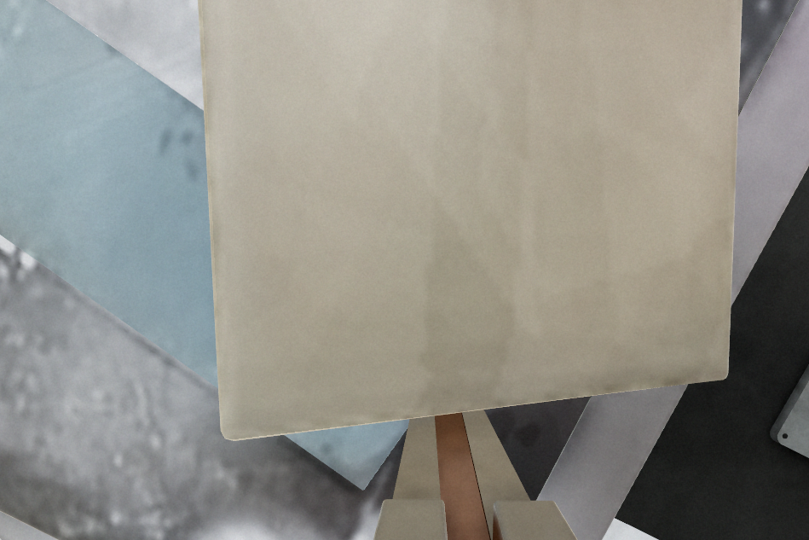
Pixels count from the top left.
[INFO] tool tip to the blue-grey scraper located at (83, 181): 15cm
